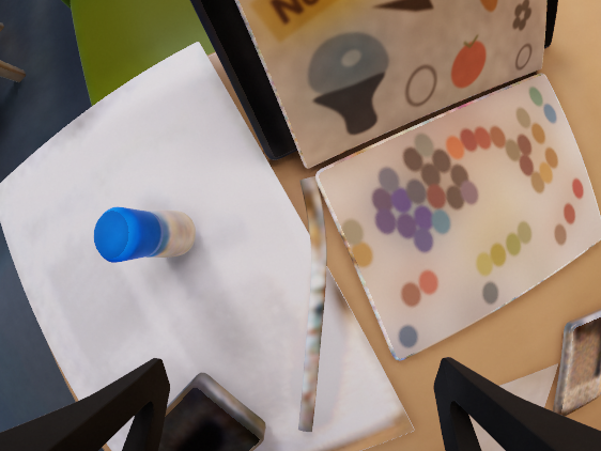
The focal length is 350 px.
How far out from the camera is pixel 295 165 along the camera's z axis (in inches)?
8.24

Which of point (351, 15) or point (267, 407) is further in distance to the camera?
point (267, 407)

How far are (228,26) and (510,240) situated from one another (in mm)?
208

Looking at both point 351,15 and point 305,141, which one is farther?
point 305,141

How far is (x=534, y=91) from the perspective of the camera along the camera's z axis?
205 millimetres

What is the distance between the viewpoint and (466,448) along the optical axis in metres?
0.080

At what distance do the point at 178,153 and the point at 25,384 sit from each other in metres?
1.355

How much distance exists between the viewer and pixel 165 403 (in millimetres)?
99

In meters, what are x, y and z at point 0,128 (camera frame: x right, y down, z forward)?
(-1.125, -0.377, 0.944)

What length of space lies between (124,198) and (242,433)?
0.541 feet

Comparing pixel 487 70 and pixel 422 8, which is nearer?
pixel 422 8

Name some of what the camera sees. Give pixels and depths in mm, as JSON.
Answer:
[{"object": "dotted white board", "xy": [418, 244], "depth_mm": 203}, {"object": "long thin strip", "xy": [316, 220], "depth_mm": 205}, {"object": "small rounded rectangular box", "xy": [572, 390], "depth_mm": 198}, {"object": "small bottle", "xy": [184, 237], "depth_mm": 184}]

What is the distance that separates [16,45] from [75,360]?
1.483 meters

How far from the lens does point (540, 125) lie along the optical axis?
0.205m

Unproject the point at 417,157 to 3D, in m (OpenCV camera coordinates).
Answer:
(0.072, -0.042, 0.204)

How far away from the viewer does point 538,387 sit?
205 millimetres

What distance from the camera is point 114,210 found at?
12.8cm

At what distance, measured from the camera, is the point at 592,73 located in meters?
0.212
